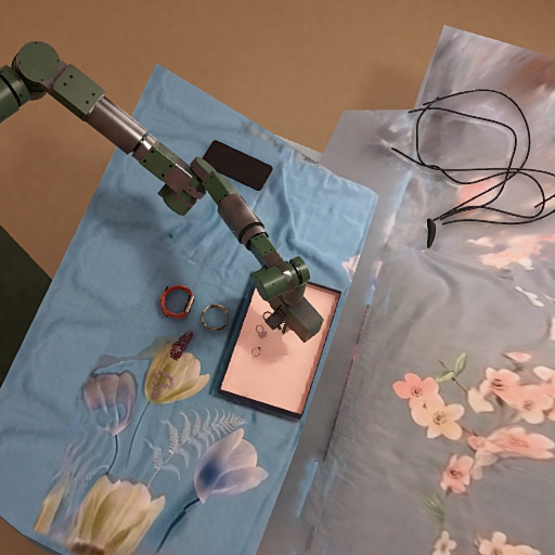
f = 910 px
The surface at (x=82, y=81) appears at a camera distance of 1.81 metres.
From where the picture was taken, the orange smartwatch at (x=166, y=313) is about 1.99 metres away.
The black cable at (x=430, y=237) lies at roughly 2.21 metres from the camera.
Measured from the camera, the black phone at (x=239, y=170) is 2.17 metres away.
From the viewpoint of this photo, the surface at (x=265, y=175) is 2.17 metres away.
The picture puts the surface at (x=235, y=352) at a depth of 1.99 metres.
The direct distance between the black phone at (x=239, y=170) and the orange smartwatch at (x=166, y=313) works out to 0.41 metres.
